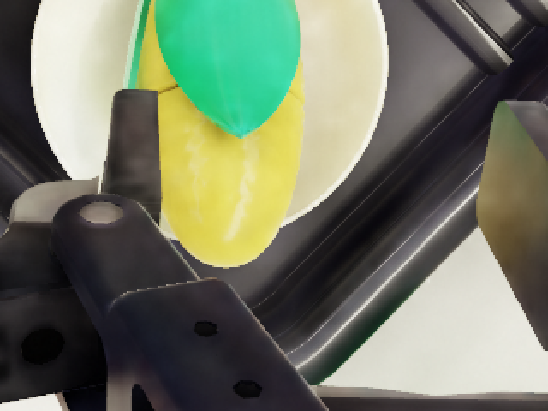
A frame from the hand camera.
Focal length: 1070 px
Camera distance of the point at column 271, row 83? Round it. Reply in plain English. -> About 23 centimeters.
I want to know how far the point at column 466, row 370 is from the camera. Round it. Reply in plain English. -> Roughly 29 centimeters.
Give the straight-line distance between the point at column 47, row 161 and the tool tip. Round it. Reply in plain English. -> 12 centimeters.
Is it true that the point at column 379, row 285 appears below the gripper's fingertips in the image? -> Yes.
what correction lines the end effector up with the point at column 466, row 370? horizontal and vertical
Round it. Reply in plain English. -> It needs 6 centimeters right and 11 centimeters down.
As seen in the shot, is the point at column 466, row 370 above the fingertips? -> No.
